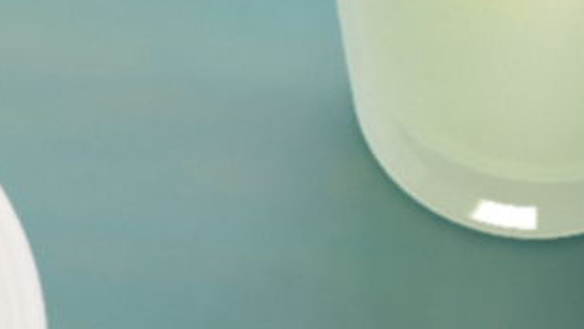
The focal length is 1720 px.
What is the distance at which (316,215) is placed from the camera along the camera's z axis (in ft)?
0.91

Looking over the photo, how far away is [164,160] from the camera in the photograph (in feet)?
0.92

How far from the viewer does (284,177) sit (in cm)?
28.0

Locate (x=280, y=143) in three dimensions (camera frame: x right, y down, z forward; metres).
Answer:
(-0.002, -0.003, 0.283)

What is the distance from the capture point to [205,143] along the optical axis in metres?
0.28

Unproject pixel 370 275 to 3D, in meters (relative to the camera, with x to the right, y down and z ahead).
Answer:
(0.012, 0.017, 0.270)

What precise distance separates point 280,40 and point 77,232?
50 mm

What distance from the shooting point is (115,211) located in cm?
27.6

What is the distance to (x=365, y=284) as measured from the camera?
0.883 ft

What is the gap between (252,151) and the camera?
283mm

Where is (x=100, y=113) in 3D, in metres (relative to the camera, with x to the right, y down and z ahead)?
(-0.032, -0.008, 0.287)

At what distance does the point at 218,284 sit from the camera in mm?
269

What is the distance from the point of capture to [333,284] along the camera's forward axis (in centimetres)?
26.9

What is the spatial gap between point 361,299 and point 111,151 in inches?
1.93

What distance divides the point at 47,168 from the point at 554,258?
0.08 metres
